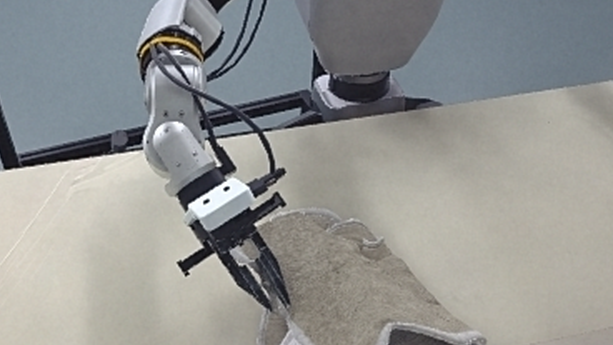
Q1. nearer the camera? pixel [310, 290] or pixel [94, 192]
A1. pixel [310, 290]

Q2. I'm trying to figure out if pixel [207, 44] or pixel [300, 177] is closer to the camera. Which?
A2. pixel [207, 44]

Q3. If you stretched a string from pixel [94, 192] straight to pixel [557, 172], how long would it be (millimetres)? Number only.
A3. 589

